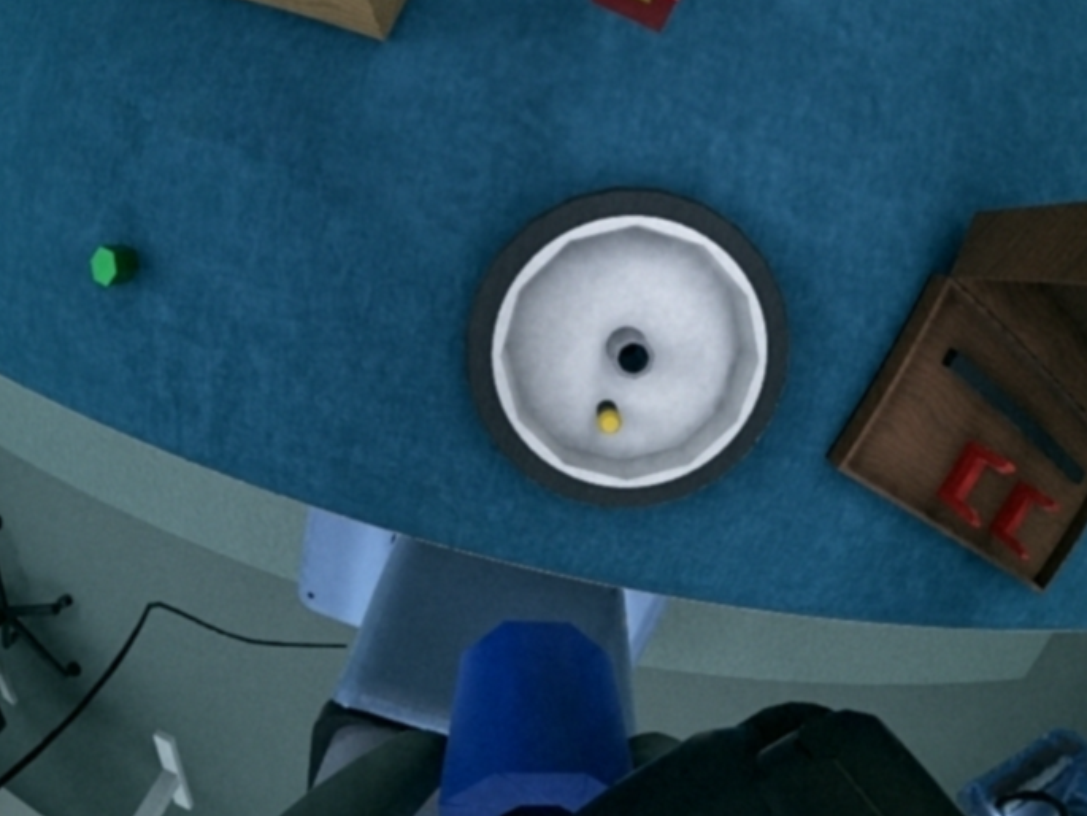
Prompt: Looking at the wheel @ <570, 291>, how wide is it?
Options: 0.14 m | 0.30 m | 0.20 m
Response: 0.14 m

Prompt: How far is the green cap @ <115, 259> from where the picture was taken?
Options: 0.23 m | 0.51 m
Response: 0.23 m

